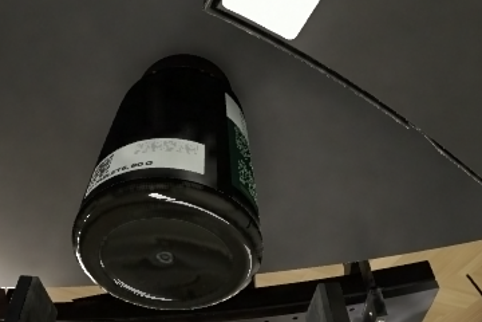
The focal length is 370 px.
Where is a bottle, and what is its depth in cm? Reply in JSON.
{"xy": [146, 248], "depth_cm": 11.6}
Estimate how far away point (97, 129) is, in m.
0.22
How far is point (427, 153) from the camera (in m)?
0.23
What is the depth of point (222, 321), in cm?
36.1
